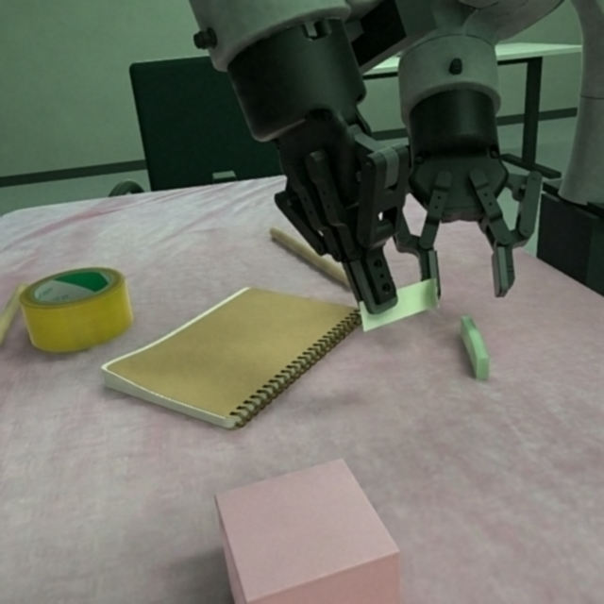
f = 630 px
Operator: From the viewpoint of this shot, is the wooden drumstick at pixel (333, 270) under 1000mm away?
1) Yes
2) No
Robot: 1) Yes
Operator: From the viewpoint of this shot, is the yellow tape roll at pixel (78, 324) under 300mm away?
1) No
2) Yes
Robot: 1) No
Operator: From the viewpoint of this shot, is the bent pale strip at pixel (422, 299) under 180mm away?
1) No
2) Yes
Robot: 1) No
